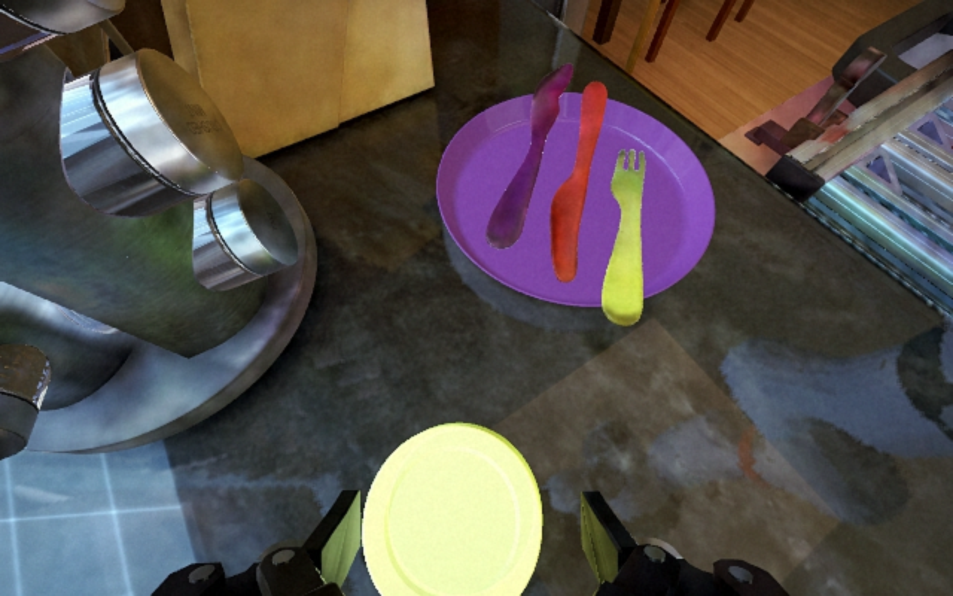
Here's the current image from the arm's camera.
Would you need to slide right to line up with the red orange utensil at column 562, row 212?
yes

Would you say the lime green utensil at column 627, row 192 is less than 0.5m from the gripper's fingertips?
yes

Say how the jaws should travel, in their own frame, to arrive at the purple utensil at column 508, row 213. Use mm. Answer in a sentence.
In the end effector's own frame, reaching the purple utensil at column 508, row 213 takes a move of 24mm to the right, 142mm up and 100mm forward.

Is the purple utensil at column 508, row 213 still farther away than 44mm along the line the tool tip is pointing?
yes

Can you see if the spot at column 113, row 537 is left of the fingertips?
yes

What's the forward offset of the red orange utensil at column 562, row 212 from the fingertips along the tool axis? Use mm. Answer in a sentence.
Moving straight along its axis, the tool tip reaches the level of the red orange utensil at column 562, row 212 after 98mm.

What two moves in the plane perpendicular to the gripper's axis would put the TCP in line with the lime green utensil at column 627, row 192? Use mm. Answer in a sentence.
Aligning the claw with the lime green utensil at column 627, row 192 in gripper coordinates takes 107mm to the right and 157mm up.

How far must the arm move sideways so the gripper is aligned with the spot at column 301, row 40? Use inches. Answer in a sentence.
I need to move sideways to line up with the spot at column 301, row 40, and the move is 4.3in to the left.

